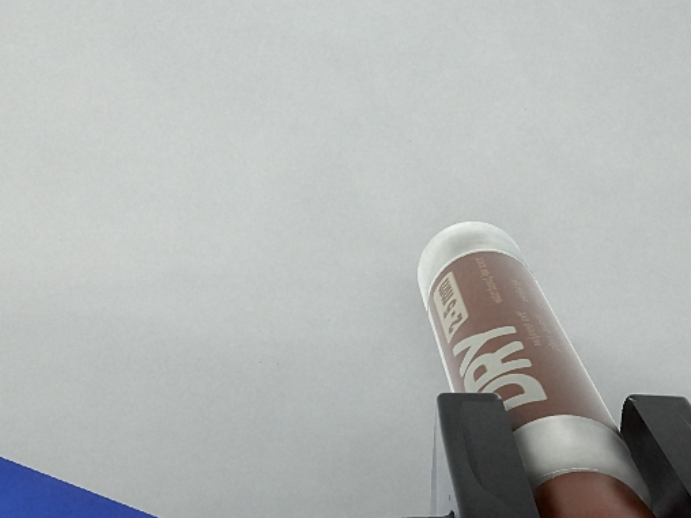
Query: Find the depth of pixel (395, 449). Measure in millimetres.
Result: Roughly 349mm.
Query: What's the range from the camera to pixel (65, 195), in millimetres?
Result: Roughly 326mm.
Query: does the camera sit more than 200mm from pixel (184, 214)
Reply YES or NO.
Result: YES.
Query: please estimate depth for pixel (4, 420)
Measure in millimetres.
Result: Roughly 342mm.
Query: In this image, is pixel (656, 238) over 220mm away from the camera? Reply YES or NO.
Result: YES.
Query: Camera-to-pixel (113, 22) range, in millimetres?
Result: Roughly 315mm.
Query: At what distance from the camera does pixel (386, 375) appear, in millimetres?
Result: Roughly 344mm.
